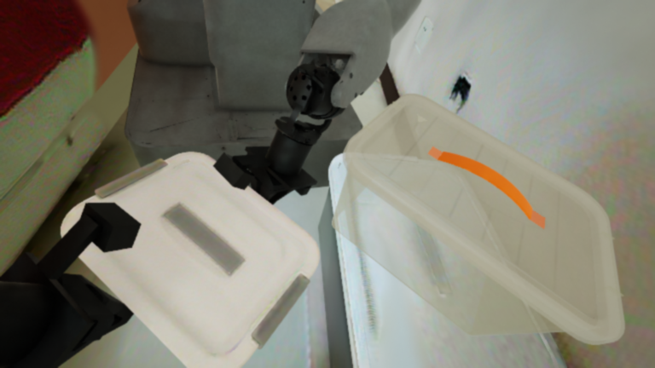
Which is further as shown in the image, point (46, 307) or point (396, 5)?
point (396, 5)

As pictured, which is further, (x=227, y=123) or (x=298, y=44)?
(x=227, y=123)

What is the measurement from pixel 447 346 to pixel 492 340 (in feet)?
0.27

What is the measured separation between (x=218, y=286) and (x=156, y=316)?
0.206 feet

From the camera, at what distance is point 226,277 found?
310 mm

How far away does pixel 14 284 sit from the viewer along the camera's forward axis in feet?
0.62

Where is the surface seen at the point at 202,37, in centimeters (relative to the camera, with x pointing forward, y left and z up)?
(59.3, 28.7, 33.6)

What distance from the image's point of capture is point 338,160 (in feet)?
1.77

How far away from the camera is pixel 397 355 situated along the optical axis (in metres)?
0.35

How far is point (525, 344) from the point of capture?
1.311 feet

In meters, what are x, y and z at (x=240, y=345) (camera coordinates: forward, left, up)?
(0.270, 0.091, -0.169)

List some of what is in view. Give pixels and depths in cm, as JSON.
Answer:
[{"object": "small white lidded box", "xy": [276, 314], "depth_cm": 29.5}]

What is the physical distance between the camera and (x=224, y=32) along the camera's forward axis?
44.9 cm

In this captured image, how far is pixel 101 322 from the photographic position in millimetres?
206

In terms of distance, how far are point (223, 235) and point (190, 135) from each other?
260mm

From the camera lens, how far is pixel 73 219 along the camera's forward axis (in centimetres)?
30.1

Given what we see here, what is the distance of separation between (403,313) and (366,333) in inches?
2.63
